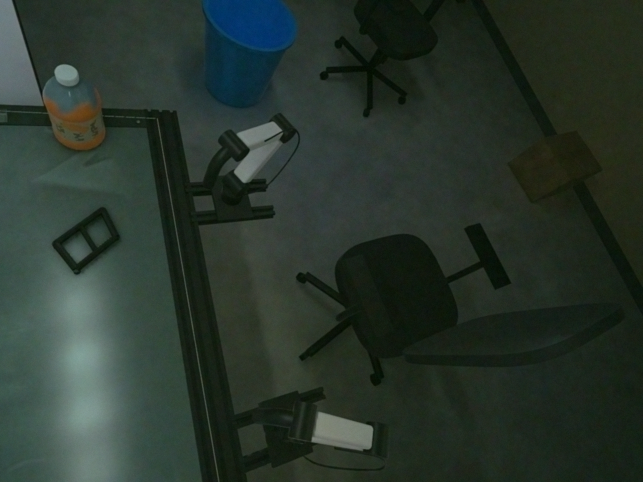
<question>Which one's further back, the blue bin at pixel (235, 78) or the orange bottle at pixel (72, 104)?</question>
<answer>The blue bin.</answer>
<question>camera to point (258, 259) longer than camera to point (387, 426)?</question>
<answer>Yes.</answer>
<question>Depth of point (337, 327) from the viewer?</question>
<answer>Approx. 178.5 cm.</answer>
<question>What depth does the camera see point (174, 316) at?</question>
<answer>Approx. 92.8 cm.</answer>
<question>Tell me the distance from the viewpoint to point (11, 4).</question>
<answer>Approx. 77.4 cm.</answer>
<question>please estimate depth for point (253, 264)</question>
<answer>Approx. 187.1 cm.</answer>
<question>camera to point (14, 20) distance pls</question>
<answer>Approx. 80.5 cm.</answer>
